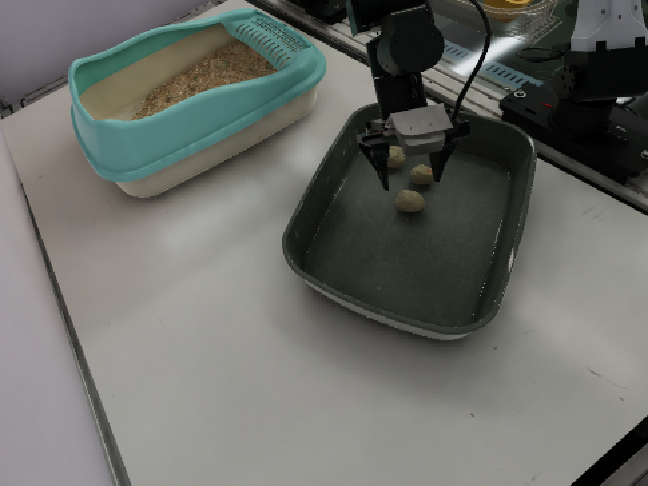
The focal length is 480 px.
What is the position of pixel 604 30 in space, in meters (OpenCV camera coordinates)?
(0.327, -0.271, 0.666)

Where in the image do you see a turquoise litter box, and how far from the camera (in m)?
(136, 68), 0.915 m

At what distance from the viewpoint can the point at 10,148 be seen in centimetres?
91.7

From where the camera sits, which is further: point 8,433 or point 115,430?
point 115,430

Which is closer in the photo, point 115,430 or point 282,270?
point 115,430

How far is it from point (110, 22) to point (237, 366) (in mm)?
953

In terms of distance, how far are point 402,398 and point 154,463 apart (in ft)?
0.96

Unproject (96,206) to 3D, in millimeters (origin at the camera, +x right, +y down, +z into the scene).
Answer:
(-414, -63, 812)

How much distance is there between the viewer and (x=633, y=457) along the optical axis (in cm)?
63.9

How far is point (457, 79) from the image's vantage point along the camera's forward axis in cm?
93.3

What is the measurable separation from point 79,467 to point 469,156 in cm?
67.5

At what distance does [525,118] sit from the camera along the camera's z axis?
0.83 m

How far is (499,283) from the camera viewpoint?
64.6 centimetres

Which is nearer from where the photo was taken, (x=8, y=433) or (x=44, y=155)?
(x=8, y=433)

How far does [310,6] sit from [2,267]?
2.877 feet

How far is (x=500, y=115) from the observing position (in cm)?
87.4

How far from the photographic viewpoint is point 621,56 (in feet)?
2.22

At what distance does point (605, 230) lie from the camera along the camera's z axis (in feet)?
2.46
